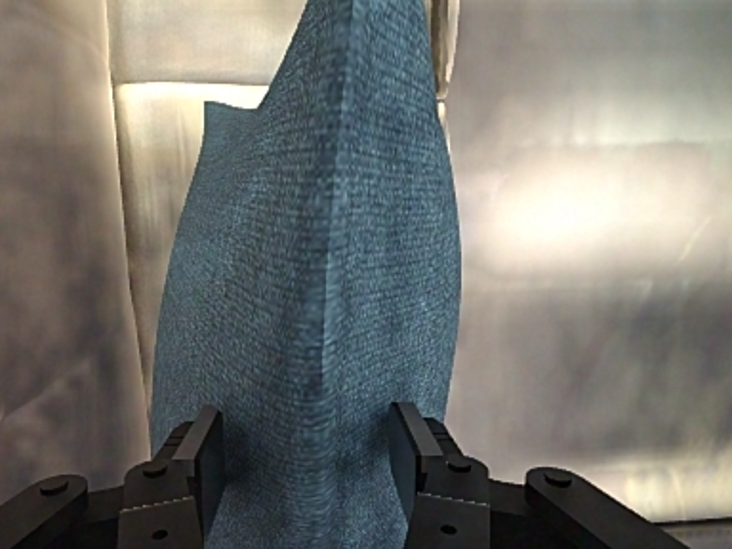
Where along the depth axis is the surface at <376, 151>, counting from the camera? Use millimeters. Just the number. 107
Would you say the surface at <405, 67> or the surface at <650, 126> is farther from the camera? surface at <650, 126>
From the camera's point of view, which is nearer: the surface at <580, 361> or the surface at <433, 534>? surface at <433, 534>
